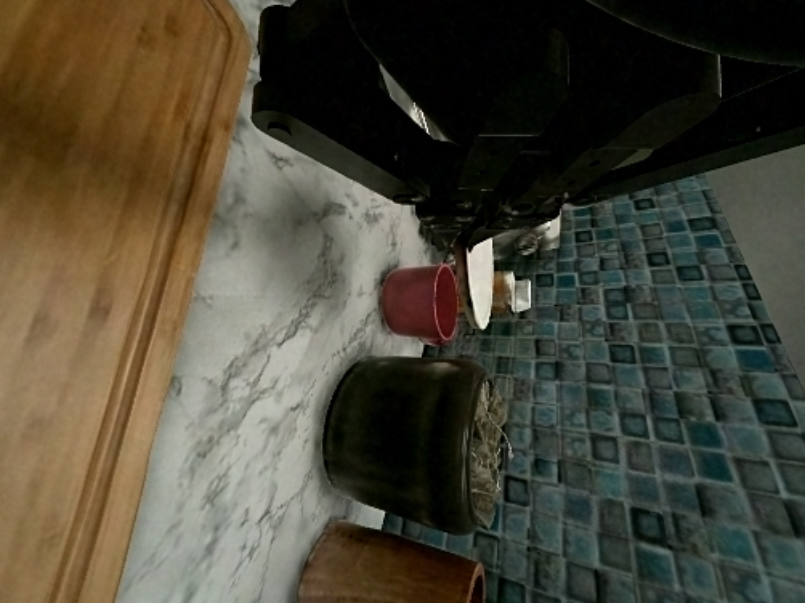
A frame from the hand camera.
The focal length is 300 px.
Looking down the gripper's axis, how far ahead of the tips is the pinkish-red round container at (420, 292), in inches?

7.3

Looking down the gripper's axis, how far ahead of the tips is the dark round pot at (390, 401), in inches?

4.1

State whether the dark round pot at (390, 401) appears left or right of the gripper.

left

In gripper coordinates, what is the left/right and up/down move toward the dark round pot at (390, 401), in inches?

left 1.7 / down 4.9

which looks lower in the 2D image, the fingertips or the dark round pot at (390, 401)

the dark round pot at (390, 401)

